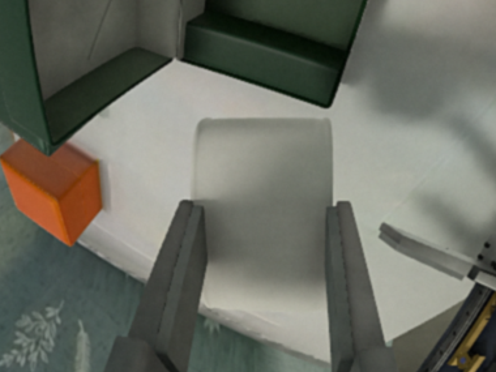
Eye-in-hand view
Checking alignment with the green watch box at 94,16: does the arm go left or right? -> left
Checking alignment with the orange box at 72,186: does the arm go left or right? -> left
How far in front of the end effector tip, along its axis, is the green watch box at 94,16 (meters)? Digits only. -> 0.106
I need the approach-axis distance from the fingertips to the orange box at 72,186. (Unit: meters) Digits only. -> 0.175
